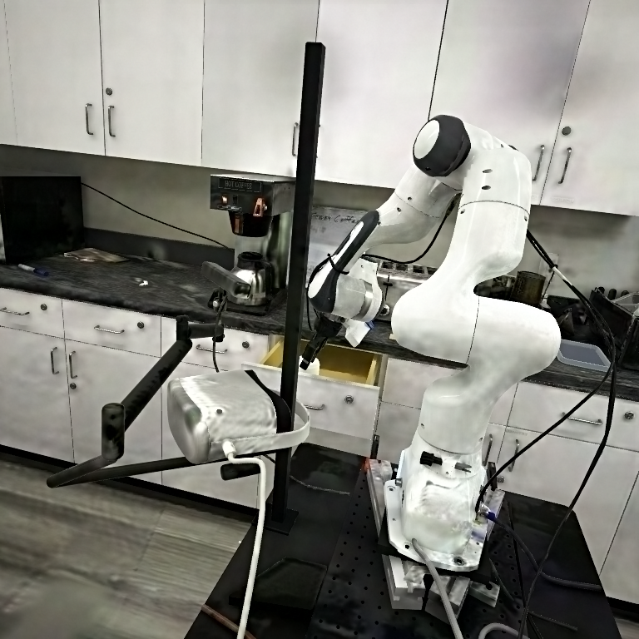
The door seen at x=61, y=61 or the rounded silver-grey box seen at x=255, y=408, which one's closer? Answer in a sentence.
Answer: The closer one is the rounded silver-grey box.
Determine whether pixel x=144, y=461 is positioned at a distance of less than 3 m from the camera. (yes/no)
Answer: yes
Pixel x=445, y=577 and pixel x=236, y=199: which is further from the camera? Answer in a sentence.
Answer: Pixel x=236, y=199 is the more distant one.
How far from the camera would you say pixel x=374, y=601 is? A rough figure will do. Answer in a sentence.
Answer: Pixel x=374, y=601 sits about 0.7 m away.
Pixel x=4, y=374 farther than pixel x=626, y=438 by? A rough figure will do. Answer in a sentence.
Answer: My estimate is 0.5 m.
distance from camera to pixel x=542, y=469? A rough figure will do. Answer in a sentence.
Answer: Its depth is about 1.5 m.
